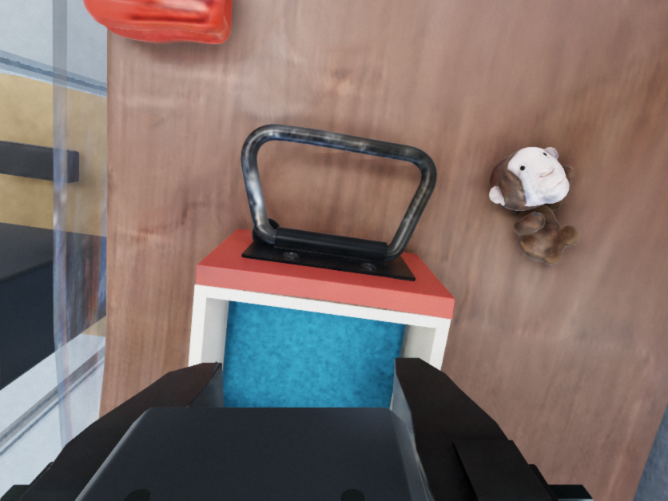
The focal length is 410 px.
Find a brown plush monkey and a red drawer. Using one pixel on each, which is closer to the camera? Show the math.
Brown plush monkey: pixel (514, 185), depth ~ 22.7 cm
Red drawer: pixel (317, 276), depth ~ 18.4 cm
Compare the depths: 18.4 < 22.7
Answer: red drawer
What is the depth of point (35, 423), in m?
0.589
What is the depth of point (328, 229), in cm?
26.0
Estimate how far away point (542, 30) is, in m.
0.235
